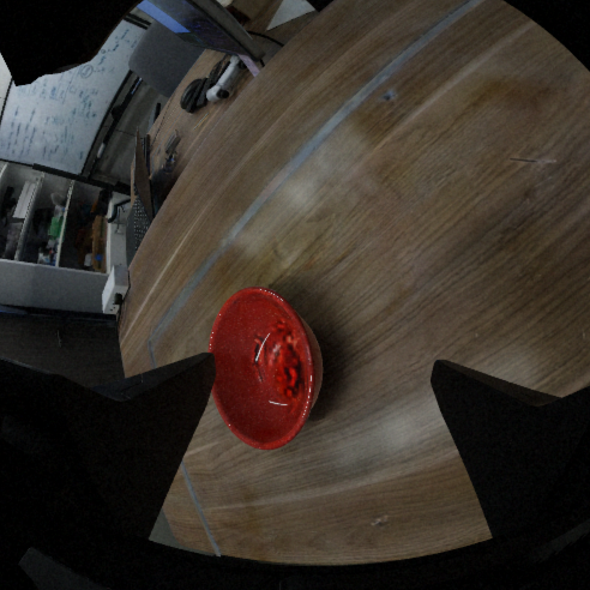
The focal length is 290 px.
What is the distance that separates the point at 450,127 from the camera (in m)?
0.219

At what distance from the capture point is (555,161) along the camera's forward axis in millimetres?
155

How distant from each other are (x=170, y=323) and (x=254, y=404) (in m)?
0.273

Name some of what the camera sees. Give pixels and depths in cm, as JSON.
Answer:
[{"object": "white box", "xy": [115, 281], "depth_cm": 66.0}, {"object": "white game controller", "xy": [234, 66], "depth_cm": 56.9}, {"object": "red bowl", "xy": [248, 371], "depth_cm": 34.4}]

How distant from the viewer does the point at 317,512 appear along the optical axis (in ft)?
0.886

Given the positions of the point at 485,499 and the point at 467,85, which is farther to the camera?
the point at 467,85

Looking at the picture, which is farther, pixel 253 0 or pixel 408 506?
pixel 253 0

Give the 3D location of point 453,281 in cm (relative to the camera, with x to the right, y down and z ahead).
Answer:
(13.0, -1.1, 21.5)

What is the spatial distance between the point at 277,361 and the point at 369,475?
0.161 metres

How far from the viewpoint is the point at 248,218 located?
1.275 feet

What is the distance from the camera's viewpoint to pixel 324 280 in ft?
0.981

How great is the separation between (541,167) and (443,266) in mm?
129

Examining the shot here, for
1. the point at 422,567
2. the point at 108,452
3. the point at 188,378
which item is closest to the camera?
the point at 422,567

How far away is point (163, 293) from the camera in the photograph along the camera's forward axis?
1.777ft

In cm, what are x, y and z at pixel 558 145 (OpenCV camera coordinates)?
(22.2, -12.7, 15.2)

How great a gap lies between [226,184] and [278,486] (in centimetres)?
44.4

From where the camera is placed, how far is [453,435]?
0.083 m

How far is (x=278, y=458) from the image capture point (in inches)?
12.37
